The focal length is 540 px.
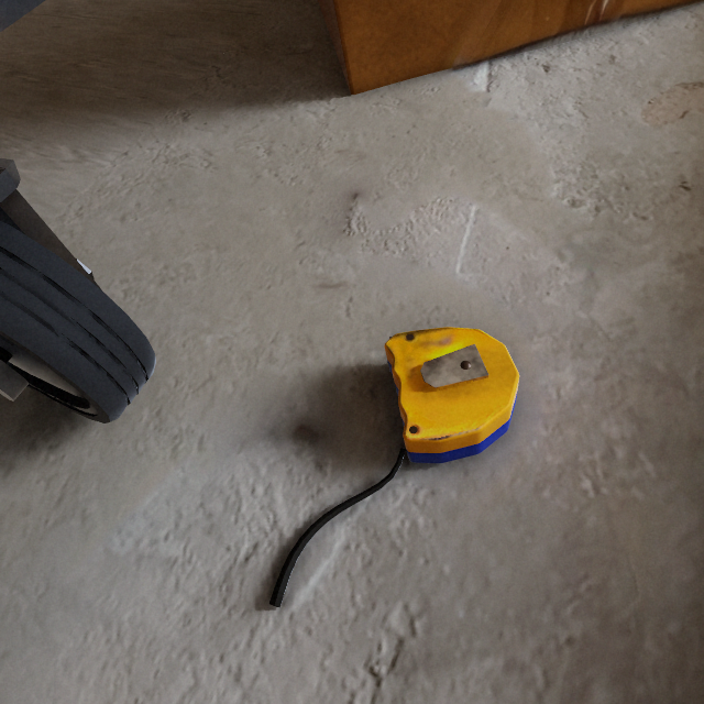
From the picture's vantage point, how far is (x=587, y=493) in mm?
281

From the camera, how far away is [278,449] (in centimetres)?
32.9

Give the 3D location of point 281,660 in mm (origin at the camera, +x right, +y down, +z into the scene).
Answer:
(-35, 152, 263)

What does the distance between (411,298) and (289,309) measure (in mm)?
89

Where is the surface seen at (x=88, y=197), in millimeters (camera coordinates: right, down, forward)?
(-258, -151, 524)

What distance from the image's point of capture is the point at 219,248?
0.446 meters

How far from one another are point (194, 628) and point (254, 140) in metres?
0.432

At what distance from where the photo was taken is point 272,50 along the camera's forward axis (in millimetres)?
629

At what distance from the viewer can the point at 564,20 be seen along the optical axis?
0.504 meters

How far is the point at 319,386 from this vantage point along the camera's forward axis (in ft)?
1.147

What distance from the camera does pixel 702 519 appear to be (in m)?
0.264

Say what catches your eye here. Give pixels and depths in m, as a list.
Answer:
- yellow blue tape measure [470,389]: 0.292 m

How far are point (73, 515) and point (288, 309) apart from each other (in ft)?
0.631

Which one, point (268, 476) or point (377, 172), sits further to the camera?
point (377, 172)

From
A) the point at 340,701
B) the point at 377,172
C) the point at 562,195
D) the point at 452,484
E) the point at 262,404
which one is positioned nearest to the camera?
the point at 340,701

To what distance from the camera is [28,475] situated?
1.154ft

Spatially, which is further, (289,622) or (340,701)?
(289,622)

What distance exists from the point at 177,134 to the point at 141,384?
0.348 meters
